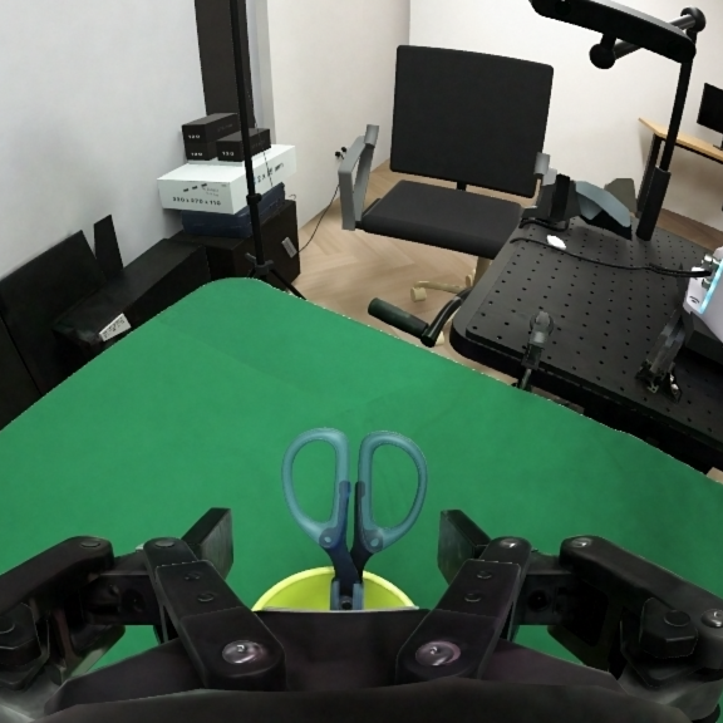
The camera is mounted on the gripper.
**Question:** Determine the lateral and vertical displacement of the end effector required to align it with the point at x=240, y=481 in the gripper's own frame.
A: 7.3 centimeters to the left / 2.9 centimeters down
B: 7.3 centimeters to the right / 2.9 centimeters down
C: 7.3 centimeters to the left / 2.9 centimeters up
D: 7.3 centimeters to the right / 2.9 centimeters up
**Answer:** A

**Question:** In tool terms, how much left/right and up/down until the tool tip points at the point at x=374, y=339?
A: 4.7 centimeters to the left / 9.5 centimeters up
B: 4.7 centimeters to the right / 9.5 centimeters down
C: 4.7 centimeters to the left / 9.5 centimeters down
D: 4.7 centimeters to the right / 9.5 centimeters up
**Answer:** D

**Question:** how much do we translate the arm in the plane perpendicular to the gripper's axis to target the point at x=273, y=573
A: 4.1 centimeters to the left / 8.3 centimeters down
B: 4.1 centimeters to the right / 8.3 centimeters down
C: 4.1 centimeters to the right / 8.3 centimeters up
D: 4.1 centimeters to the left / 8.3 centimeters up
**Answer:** A

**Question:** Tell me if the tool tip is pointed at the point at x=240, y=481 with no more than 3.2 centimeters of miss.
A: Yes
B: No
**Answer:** B

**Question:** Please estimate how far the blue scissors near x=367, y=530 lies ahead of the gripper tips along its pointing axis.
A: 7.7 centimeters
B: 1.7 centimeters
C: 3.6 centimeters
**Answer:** C

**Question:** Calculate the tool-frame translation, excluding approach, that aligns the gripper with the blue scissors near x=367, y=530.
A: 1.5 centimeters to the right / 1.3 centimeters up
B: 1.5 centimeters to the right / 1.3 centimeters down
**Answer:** B

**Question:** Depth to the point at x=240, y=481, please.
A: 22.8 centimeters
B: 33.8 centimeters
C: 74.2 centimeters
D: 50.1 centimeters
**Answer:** B

